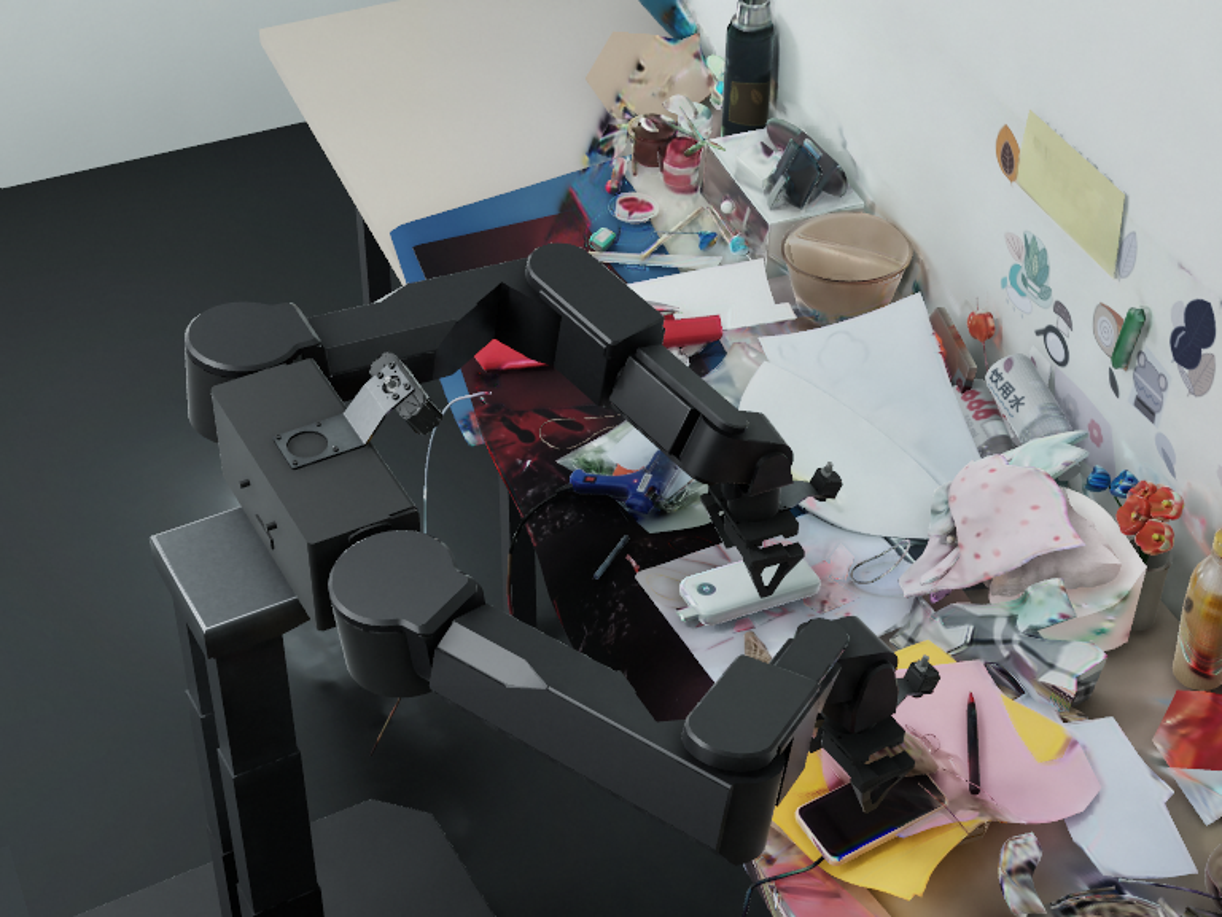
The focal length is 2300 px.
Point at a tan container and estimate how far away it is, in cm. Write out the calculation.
Location: (825, 273)
Edges: (790, 279), (911, 242)
Span in pixels = √((911 - 790)² + (279 - 242)²) = 127 px
Real span ≈ 17.1 cm
Distance from the camera = focal length × real span / span in pixels = 2300 × 17.1 / 127 = 309.7 cm
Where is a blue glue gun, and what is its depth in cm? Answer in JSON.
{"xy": [648, 476], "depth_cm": 271.4}
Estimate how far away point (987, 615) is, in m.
2.551
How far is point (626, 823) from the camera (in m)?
3.379
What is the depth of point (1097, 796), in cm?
240.8
